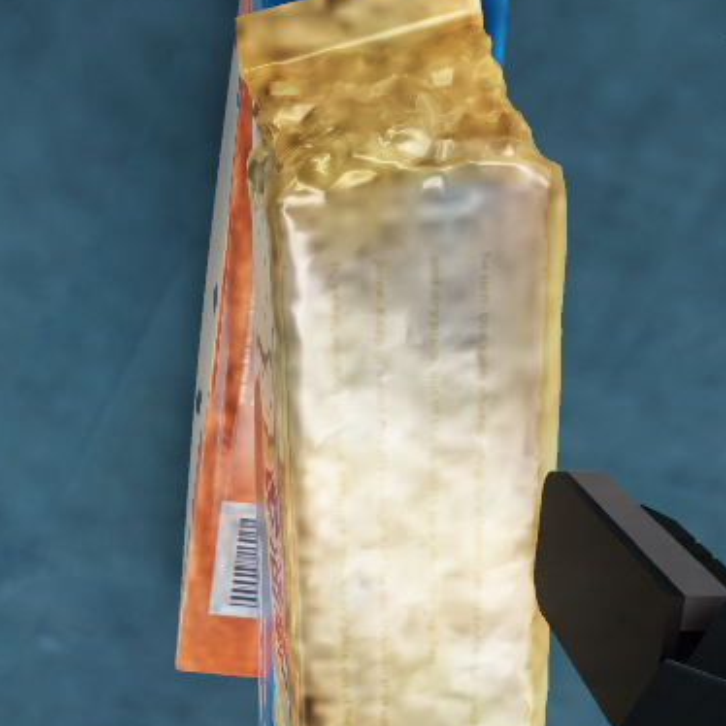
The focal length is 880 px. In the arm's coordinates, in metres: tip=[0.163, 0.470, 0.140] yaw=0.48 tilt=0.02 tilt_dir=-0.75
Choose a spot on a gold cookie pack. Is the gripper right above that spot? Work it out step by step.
Gold cookie pack: at (367, 231)
Going straight down, the gripper lands at: (238, 319)
Gap right in the image ≈ 0.023 m
Gap up in the image ≈ 0.037 m
Image right, in the arm's axes = (cos(yaw), sin(yaw)) = (cos(0.48), sin(0.48)) = (0.887, 0.462)
Image up, in the arm's axes = (-sin(yaw), cos(yaw)) = (-0.462, 0.887)
Move = gap right × image right + gap up × image up = 0.023 × (0.887, 0.462) + 0.037 × (-0.462, 0.887) = (0.003, 0.043) m
New position = tip + move = (0.163, 0.470) + (0.003, 0.043) = (0.166, 0.513) m
Distance to move = √(0.003² + 0.043²) = 0.043 m
Lined up (within 0.02 m)? 0.043 ≥ 0.02, so no
